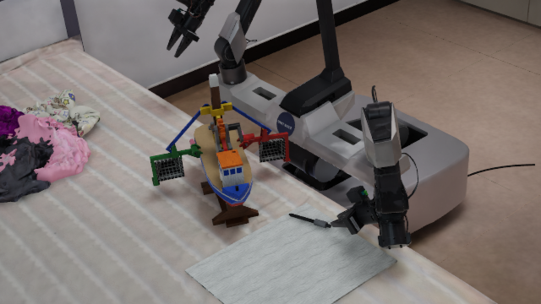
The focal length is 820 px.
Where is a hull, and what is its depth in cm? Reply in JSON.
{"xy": [231, 195], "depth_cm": 202.4}
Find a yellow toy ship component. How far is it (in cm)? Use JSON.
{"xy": [228, 106], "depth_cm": 215.1}
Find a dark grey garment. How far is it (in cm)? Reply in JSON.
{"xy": [24, 181], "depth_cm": 233.3}
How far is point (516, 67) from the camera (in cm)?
366.3
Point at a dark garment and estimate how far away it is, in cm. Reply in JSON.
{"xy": [43, 156], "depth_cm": 239.5}
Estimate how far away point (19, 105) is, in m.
2.793
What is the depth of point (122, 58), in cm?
340.0
